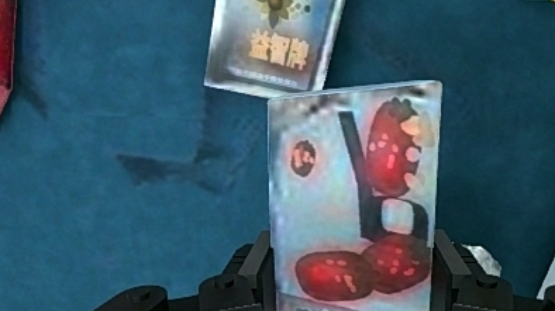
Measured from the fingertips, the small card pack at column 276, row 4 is 0.136 m away.
